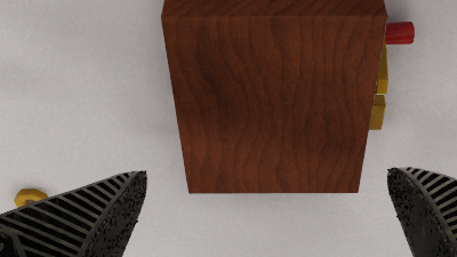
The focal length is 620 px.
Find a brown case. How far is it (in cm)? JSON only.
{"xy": [248, 85], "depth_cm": 18.6}
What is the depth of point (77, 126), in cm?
24.1
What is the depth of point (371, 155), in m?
0.254
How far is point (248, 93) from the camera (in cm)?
18.8
